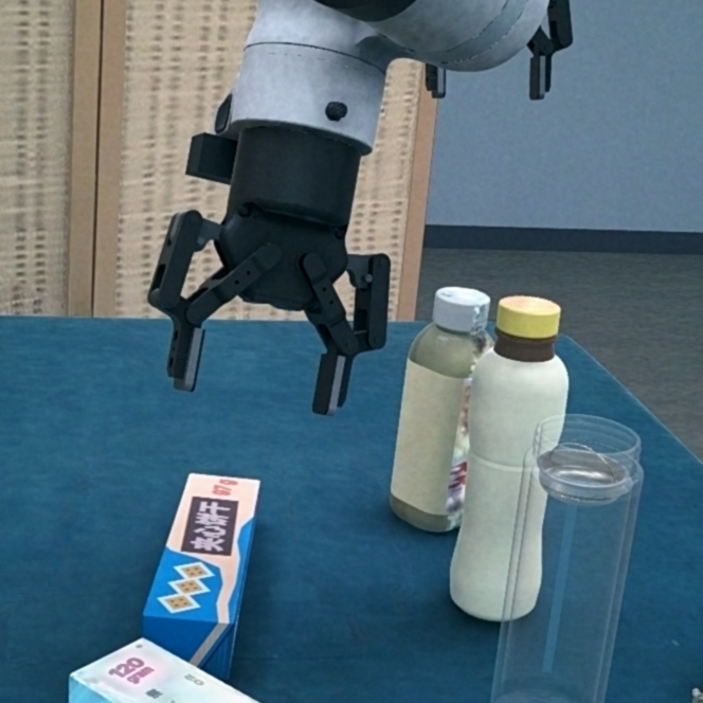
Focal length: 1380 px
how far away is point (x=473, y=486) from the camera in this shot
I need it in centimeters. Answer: Roughly 92.2 cm.
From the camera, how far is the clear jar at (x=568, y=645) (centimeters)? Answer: Close to 78.1 cm.
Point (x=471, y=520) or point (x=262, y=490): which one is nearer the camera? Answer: Point (x=471, y=520) is nearer.
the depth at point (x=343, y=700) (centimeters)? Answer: Around 84.1 cm.
